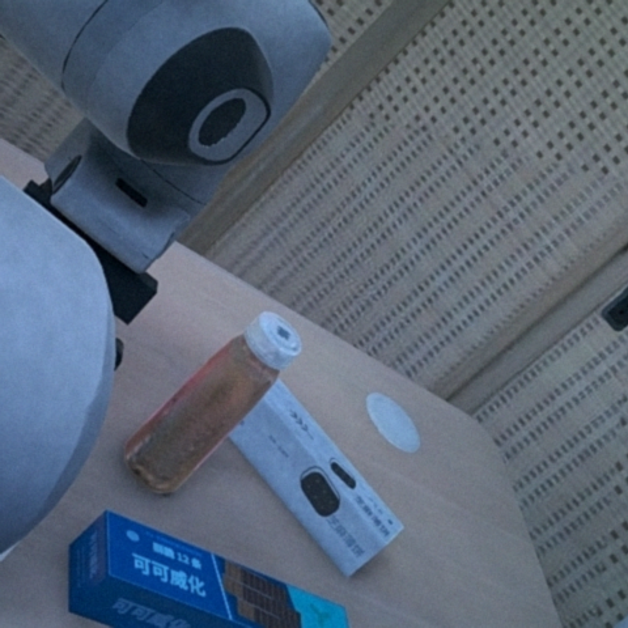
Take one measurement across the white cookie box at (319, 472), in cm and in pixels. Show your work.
Physical size ≈ 6.3 cm
Endpoints: (284, 502), (341, 454)
Size in the image = √((341 - 284)² + (502 - 454)²) = 75 px
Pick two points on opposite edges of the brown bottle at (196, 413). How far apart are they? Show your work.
Physical size ≈ 5.0 cm
Endpoints: (175, 392), (223, 440)
Size in the image = √((223 - 175)² + (440 - 392)²) = 68 px
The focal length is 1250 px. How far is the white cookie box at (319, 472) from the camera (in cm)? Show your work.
Distance from the camera = focal length · physical size / size in the image = 1250 · 6.3 / 75 = 105.0 cm
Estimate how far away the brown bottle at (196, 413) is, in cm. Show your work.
Distance from the camera = focal length · physical size / size in the image = 1250 · 5.0 / 68 = 91.9 cm
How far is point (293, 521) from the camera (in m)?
1.034
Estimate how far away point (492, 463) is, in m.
1.402
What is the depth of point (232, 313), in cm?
119.4
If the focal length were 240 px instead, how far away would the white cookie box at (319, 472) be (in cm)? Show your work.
Distance from the camera = focal length · physical size / size in the image = 240 · 6.3 / 75 = 20.2 cm
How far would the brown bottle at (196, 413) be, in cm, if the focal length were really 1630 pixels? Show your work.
Distance from the camera = focal length · physical size / size in the image = 1630 · 5.0 / 68 = 119.9 cm
